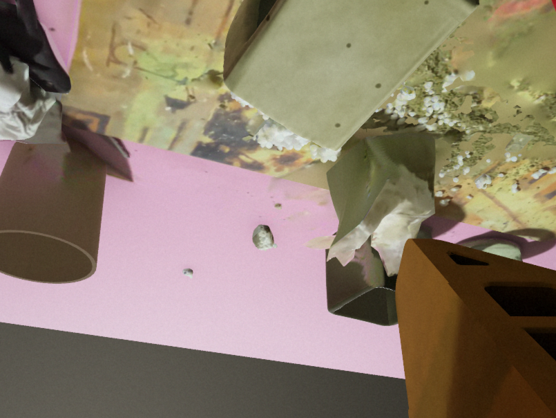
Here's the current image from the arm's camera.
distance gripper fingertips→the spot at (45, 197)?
approx 298 millimeters
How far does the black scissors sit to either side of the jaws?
Roughly 129 millimeters to the left for the black scissors.
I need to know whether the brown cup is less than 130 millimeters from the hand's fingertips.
No.
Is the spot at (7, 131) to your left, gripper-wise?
Yes.
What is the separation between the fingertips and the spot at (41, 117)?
roughly 293 millimeters
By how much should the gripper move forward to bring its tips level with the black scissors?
231 millimeters.
